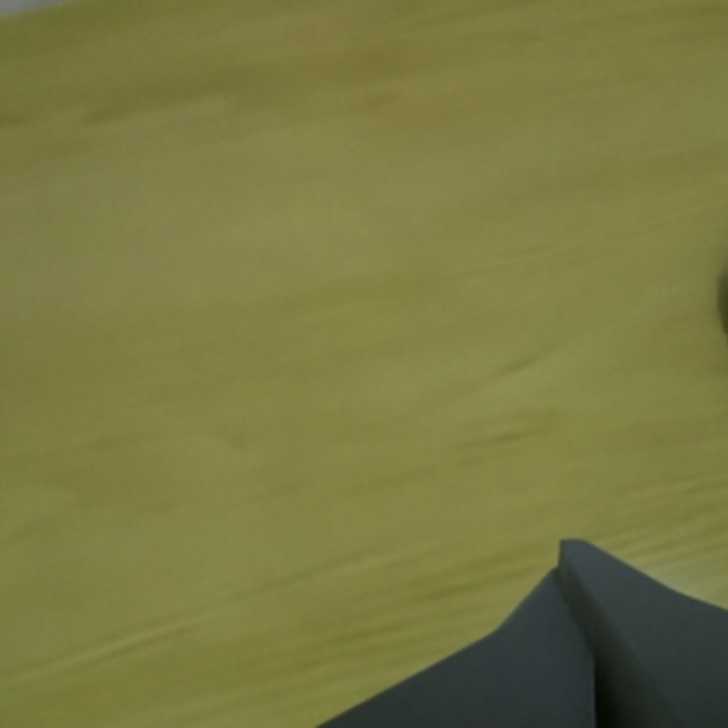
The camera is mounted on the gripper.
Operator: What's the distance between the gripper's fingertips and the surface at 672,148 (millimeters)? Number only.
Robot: 352
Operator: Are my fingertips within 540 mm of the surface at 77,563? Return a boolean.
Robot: True
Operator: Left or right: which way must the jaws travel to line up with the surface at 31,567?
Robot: left
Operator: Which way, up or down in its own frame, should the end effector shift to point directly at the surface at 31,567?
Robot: down
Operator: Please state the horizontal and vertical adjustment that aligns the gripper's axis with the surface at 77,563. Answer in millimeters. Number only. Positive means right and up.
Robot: (-140, -116)
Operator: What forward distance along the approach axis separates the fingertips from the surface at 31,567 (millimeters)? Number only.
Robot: 215
